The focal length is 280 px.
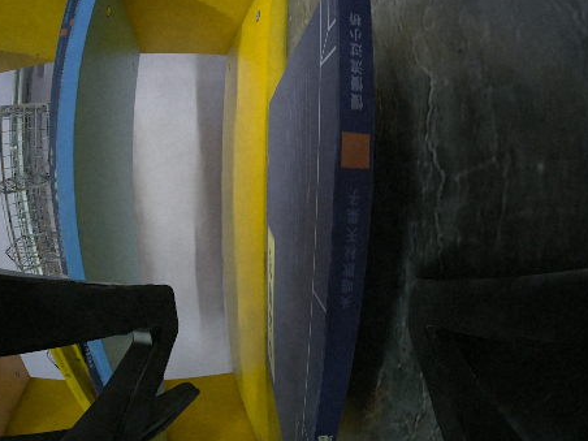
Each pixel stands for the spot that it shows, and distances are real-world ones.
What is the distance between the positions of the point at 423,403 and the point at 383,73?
0.360ft

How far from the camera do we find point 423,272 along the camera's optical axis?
7.3cm

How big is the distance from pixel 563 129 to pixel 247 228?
0.208 meters

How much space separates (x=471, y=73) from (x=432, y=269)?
0.174 ft

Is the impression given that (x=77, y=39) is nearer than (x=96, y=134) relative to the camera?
Yes

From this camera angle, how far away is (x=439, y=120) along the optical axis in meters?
0.064

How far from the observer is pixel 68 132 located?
118 millimetres

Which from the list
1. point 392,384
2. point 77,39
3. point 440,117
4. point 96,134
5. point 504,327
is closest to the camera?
point 504,327

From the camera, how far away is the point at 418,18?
0.205 ft

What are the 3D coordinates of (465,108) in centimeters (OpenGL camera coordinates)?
(4.2, 2.7, -5.6)

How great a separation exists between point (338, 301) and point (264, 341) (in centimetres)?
16.4

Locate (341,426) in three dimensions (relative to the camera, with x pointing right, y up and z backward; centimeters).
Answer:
(2.5, -10.7, -11.6)

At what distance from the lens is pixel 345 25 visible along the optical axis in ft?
0.136

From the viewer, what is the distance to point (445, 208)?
0.214 ft

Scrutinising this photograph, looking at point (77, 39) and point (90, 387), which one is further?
point (90, 387)

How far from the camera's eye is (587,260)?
0.030m

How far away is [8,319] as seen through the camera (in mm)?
19
